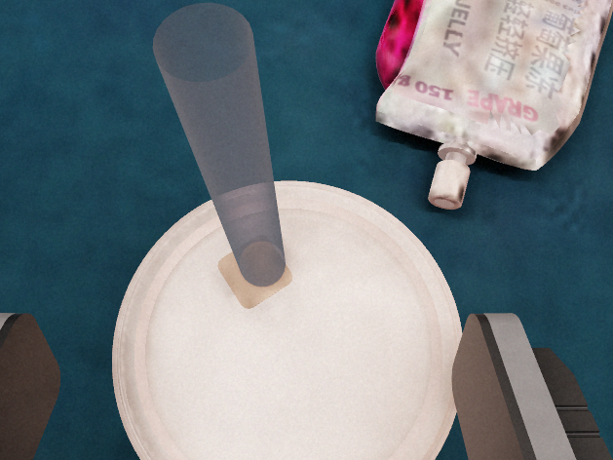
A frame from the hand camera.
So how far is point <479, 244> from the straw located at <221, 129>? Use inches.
8.2
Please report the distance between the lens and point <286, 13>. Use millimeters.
279
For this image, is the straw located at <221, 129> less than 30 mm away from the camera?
nope
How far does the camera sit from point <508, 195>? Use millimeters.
256
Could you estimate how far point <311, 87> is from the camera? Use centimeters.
26.8
